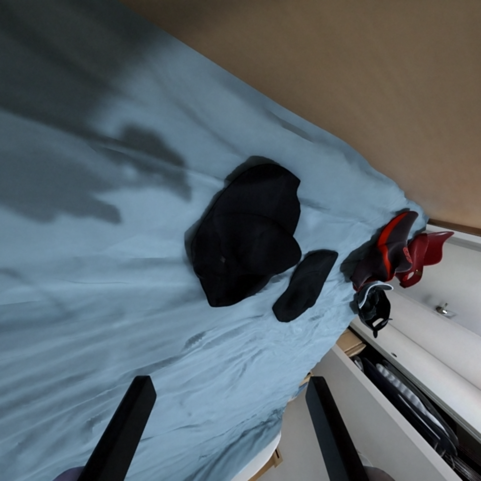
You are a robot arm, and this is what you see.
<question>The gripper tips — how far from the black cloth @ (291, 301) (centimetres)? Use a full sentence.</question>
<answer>The distance separating the black cloth @ (291, 301) from the fingertips is 36.5 centimetres.</answer>
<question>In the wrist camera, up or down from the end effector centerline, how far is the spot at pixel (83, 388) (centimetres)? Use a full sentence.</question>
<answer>On the wrist cam picture, the spot at pixel (83, 388) is away from where the fingers aim, vertically, by 23.3 centimetres down.</answer>
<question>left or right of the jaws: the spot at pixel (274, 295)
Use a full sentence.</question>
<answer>To center on the spot at pixel (274, 295), the arm must translate right.</answer>
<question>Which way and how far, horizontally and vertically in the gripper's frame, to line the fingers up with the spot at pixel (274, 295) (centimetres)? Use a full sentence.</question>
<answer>The alignment correction needed for the spot at pixel (274, 295) in the gripper frame is 9.3 centimetres right and 15.2 centimetres down.</answer>
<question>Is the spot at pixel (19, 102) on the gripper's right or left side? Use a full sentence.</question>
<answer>The spot at pixel (19, 102) lies to the gripper's left.</answer>
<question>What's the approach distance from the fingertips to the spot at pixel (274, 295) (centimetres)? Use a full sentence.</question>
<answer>In the gripper's forward direction, the gap from the tips to the spot at pixel (274, 295) measures 23.7 centimetres.</answer>
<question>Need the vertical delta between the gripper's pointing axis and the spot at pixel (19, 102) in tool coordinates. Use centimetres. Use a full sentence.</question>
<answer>Viewed through the wrist-mounted camera, the spot at pixel (19, 102) is displaced vertically from the gripper's boresight by 16.8 centimetres up.</answer>
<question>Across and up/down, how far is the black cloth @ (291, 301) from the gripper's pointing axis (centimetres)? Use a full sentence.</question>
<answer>To center the black cloth @ (291, 301) on the tool axis, the gripper moves 15.3 centimetres right and 19.8 centimetres down.</answer>
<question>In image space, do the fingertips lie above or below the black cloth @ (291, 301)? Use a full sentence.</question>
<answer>The fingertips appear below the black cloth @ (291, 301) in the shot.</answer>
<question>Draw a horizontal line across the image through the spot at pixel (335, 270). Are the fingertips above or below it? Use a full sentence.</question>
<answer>In the image, the fingertips are below the spot at pixel (335, 270).</answer>
